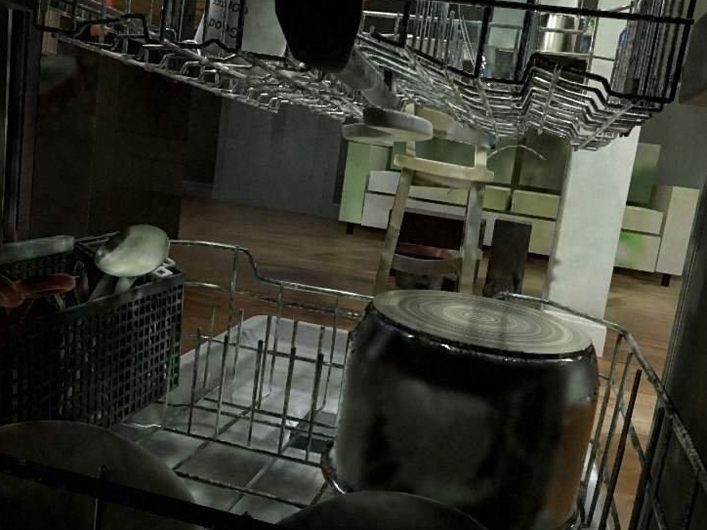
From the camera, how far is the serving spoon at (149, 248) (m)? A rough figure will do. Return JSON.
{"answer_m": 0.64}
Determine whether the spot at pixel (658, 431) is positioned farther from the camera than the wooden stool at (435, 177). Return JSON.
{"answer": false}
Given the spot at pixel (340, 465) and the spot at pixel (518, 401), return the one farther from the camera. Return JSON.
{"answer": "spot at pixel (340, 465)"}
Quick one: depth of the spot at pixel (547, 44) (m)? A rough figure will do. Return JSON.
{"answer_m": 2.32}
